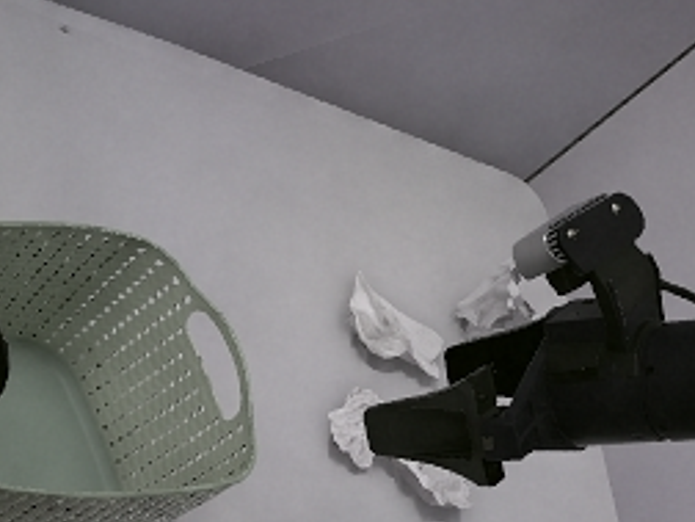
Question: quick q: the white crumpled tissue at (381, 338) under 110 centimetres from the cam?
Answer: no

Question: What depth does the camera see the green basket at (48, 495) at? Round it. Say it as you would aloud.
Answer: one hundred eighty centimetres

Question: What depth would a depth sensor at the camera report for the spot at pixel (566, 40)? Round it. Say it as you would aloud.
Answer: two hundred thirty centimetres

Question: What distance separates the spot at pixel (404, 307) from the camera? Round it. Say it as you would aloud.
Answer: two hundred twenty-four centimetres

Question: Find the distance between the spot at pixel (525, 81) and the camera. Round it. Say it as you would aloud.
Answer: two hundred thirty-three centimetres

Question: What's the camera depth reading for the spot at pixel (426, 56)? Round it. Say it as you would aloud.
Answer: two hundred twenty-nine centimetres

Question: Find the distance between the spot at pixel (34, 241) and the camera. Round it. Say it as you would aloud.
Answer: one hundred ninety-two centimetres

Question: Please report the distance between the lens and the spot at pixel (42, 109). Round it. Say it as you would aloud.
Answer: two hundred eleven centimetres

